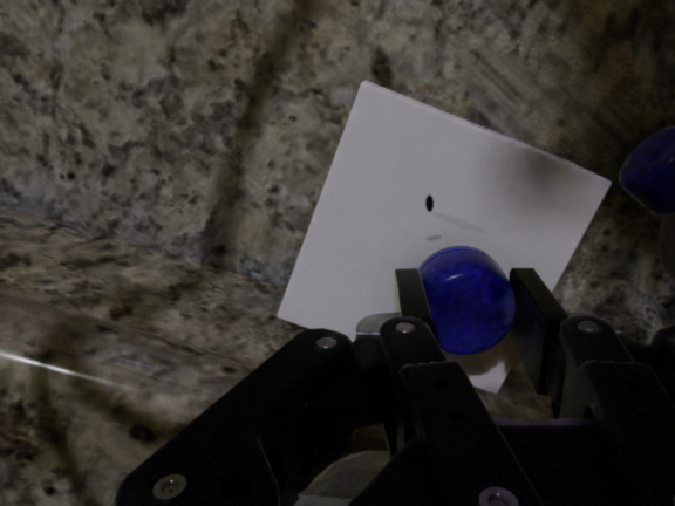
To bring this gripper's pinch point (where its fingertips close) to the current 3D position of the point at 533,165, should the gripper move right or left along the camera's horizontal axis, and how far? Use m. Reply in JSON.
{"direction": "right", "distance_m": 0.033}

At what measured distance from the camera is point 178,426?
0.523 feet

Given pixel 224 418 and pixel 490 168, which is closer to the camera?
pixel 224 418

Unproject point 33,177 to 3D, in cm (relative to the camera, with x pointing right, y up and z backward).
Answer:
(-14.3, 3.6, -25.8)

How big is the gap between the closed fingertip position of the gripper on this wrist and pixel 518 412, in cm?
8.1

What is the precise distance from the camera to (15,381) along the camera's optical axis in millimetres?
158

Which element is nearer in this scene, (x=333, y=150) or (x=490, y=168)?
(x=490, y=168)

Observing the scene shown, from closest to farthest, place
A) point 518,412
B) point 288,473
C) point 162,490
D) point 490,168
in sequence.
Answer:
1. point 162,490
2. point 288,473
3. point 490,168
4. point 518,412

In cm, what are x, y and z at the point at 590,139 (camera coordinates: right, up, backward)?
(11.2, 5.0, -23.5)

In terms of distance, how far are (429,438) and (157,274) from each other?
0.612 feet

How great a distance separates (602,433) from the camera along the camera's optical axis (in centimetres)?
8.8

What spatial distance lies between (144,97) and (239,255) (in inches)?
3.27

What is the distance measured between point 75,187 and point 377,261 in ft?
0.496

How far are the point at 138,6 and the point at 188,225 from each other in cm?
9.7

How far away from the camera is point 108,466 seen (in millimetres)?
165

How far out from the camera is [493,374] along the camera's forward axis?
0.733 feet

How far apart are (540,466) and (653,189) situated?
15.6 cm

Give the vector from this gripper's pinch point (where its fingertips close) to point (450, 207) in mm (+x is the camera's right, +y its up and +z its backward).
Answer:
(4, 31, -32)

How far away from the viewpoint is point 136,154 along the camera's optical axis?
0.251 metres

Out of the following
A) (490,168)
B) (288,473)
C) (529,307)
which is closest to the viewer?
(288,473)

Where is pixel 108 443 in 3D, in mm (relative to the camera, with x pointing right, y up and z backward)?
(-68, -56, -162)

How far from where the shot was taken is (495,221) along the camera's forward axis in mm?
202

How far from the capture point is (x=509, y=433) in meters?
0.092

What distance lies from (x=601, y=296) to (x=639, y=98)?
93 mm

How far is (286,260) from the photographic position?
26.3 centimetres

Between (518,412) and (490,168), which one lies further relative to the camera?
(518,412)

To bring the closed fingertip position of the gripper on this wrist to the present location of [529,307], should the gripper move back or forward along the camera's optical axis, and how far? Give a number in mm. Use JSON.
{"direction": "back", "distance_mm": 25}
